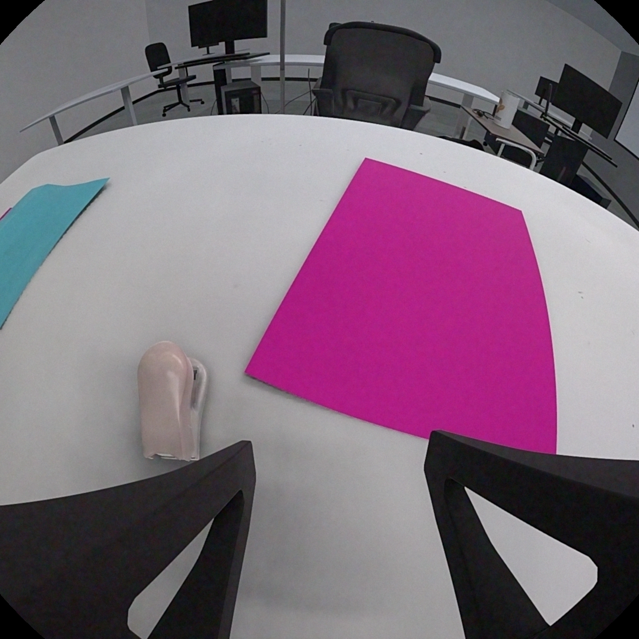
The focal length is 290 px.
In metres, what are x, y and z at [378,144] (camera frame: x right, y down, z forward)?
(0.087, -0.262, 0.373)

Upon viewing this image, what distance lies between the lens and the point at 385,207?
0.867ft

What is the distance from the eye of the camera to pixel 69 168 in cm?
36.4

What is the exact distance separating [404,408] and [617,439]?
8.17 inches

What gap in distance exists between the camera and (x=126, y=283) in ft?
0.654

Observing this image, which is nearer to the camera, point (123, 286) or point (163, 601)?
point (163, 601)

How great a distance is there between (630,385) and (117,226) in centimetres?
55.1

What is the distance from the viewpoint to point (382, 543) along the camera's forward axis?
113 millimetres

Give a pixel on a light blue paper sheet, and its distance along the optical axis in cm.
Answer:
(45, 215), 25.4 cm

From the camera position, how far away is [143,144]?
1.259 feet

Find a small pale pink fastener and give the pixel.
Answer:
[161,392]

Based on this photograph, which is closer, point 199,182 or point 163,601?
point 163,601

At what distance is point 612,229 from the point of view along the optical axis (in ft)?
1.128

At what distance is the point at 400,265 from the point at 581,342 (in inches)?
7.45

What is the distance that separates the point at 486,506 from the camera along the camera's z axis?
0.121 meters

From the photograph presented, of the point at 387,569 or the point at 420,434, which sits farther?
the point at 420,434

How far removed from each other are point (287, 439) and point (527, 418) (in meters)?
0.155

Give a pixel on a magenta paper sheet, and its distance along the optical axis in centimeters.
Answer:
(465, 308), 19.9 centimeters

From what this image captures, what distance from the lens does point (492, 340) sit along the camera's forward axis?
0.184m

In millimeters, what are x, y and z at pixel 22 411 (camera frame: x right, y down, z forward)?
(-224, 69, 128)
